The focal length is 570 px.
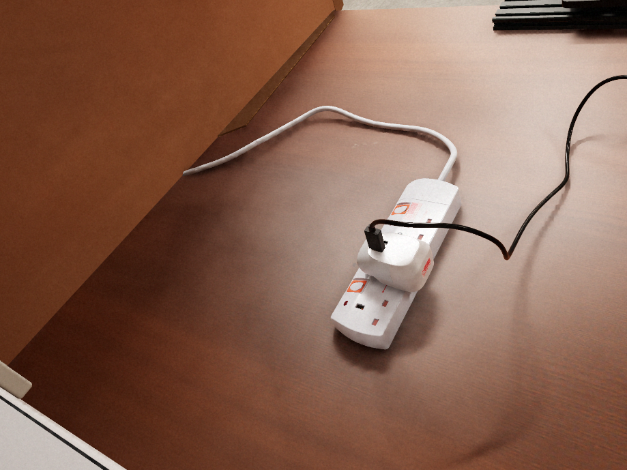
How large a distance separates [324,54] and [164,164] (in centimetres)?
33.4

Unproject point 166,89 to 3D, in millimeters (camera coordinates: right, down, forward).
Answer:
(-202, -202, 783)

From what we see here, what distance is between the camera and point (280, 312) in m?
0.617

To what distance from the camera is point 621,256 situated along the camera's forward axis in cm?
52.7

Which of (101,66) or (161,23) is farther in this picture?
(161,23)

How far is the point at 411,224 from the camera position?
459 mm

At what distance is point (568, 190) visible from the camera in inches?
23.47

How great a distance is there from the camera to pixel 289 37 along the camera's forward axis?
3.148ft

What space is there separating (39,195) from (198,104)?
267 millimetres

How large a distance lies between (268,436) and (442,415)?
160 mm

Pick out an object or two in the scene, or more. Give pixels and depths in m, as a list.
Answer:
- white charger plug adapter [412, 261]: 0.530 m
- white power strip [362, 322]: 0.543 m
- black usb charging cable [488, 237]: 0.460 m

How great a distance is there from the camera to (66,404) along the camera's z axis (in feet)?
2.078

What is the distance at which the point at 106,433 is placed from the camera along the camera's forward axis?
1.935ft

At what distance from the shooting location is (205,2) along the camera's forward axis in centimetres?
79.7

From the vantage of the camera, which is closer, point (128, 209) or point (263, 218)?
point (263, 218)

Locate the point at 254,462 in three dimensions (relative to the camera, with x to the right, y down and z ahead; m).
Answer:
(-0.053, 0.204, 0.515)

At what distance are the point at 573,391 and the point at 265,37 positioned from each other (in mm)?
696
